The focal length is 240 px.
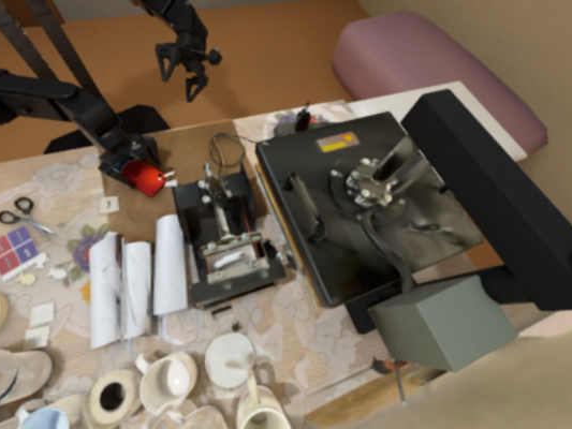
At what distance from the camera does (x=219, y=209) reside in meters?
0.492

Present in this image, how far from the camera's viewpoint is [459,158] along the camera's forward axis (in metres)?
0.334

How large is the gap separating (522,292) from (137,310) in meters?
0.615

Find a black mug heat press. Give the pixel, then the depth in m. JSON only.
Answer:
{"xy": [238, 266], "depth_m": 0.459}

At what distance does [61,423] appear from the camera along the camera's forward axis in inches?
16.36

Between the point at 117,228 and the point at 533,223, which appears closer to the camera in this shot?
the point at 533,223

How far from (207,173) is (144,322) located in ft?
1.099

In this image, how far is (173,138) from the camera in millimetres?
719

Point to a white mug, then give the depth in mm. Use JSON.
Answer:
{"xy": [174, 378], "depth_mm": 479}

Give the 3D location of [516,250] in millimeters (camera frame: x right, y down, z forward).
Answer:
(262, 41, 309)

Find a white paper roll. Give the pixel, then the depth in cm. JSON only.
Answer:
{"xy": [104, 254], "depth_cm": 50.6}

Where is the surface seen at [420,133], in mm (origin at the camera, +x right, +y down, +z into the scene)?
(188, -117, 372)

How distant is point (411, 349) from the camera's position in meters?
0.369

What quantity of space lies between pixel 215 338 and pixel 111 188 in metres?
0.478

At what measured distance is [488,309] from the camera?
34.9 centimetres

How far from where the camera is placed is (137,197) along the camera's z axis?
0.623 metres

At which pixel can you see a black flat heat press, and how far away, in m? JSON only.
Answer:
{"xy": [378, 205], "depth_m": 0.513}

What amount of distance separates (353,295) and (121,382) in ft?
1.467

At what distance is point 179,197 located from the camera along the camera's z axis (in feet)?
1.715

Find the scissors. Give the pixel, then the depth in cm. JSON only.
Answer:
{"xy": [29, 221], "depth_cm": 54.0}

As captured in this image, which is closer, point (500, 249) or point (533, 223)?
point (533, 223)
